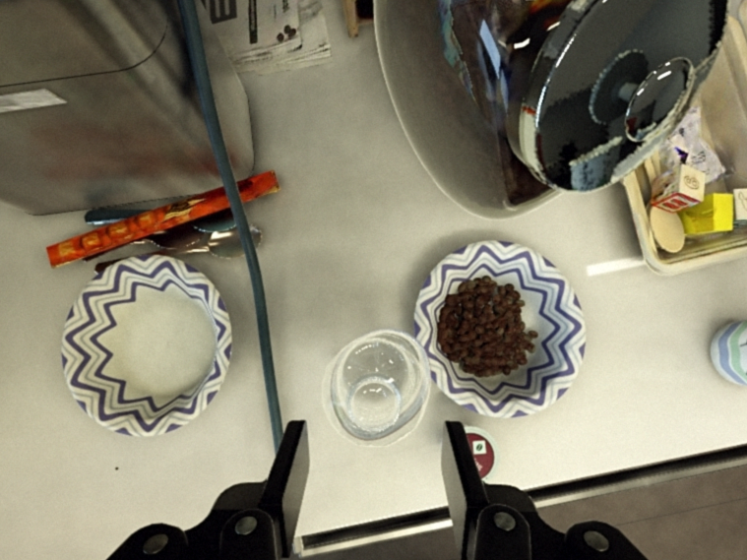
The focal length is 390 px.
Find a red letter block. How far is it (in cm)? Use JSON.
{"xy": [682, 181], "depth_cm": 33.3}
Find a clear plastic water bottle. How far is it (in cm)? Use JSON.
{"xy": [357, 385], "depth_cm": 18.0}
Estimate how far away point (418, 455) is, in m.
0.364
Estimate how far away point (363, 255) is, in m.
0.375
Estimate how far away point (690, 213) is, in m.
0.353
